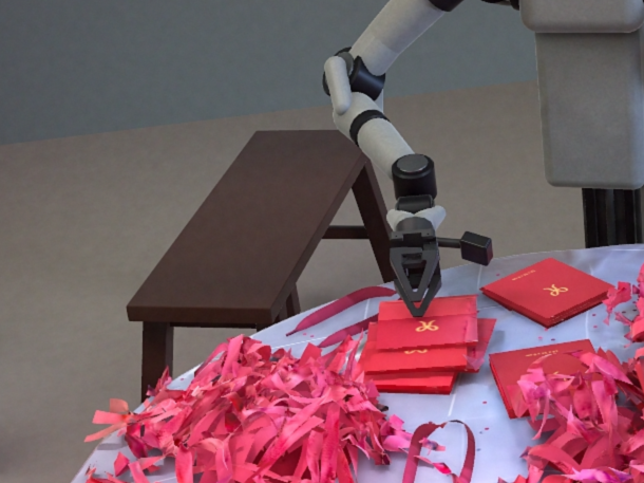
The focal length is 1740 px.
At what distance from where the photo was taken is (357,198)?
4.02 meters

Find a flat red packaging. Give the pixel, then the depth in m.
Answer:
(458, 317), 2.437 m

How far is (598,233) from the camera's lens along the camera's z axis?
3.05 metres

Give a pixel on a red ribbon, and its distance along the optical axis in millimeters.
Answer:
[303, 326], 2537 millimeters

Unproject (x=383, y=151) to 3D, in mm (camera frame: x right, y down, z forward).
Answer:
(93, -136, 2638)

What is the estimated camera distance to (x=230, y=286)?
3366mm

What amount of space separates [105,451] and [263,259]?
119.3 cm

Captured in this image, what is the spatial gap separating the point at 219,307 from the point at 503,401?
1.10 meters

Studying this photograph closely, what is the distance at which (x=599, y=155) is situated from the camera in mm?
2843

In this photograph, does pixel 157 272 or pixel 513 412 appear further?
pixel 157 272

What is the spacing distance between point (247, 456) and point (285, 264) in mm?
1264

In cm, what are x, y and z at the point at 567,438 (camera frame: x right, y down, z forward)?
(29.8, 23.8, 211.7)

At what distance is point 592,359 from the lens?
7.212ft

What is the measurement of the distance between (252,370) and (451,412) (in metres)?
0.27

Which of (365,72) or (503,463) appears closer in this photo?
(503,463)

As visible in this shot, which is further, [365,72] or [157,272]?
[157,272]

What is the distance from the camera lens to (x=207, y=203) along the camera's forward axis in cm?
374.4

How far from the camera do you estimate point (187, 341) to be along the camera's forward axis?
4.33m

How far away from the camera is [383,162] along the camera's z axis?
2.63 metres
